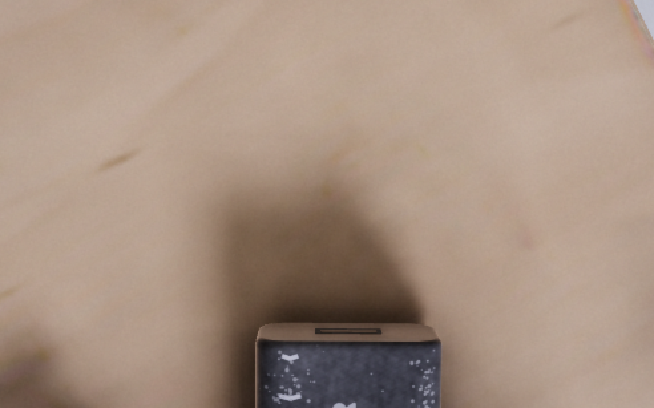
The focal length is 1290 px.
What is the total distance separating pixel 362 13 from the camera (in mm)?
254

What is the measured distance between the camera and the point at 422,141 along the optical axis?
256 millimetres

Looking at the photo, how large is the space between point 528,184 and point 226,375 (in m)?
0.072

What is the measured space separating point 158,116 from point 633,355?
0.106 metres

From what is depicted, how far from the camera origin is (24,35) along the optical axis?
0.254 m

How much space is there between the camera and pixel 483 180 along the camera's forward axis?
0.841 feet

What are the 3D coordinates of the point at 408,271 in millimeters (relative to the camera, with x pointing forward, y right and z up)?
(258, 16, -14)

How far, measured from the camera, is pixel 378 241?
0.844 ft

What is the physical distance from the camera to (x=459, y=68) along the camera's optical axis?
25.5 centimetres

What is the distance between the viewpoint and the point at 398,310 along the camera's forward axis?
258 millimetres

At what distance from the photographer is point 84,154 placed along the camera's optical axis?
0.255m

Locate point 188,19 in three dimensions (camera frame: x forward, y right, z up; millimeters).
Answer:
(254, -27, 36)

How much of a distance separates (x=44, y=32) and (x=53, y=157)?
24 mm

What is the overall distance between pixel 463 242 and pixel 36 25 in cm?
9.4

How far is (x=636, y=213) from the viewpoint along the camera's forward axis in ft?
0.844

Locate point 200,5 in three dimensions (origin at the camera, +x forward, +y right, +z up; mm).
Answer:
(253, -25, 38)
